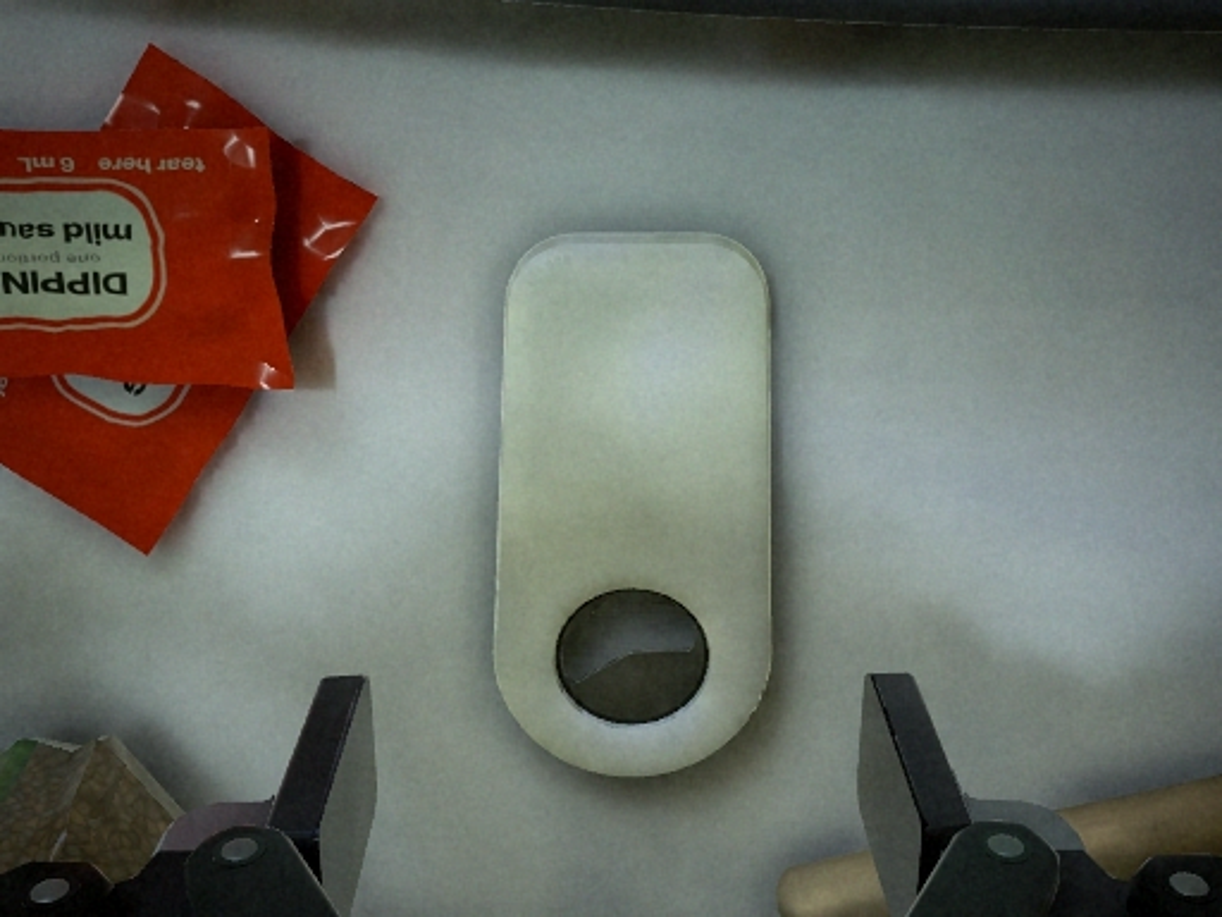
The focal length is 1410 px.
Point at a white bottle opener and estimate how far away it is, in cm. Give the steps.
Location: (669, 366)
Opposite edges: (499, 503), (770, 503)
Size in the image = 770 - 499 = 271 px
Actual size: about 4.7 cm
Distance = focal length * actual size / size in the image = 1410 * 4.7 / 271 = 24.5 cm
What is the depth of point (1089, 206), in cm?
23.5
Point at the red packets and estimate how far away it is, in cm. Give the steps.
Location: (79, 239)
Opposite edges: (146, 128), (146, 384)
Size in the image = 384 - 128 = 256 px
Actual size: about 4.2 cm
Distance = focal length * actual size / size in the image = 1410 * 4.2 / 256 = 23.1 cm
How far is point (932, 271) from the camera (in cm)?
23.9
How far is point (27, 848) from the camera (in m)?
0.239
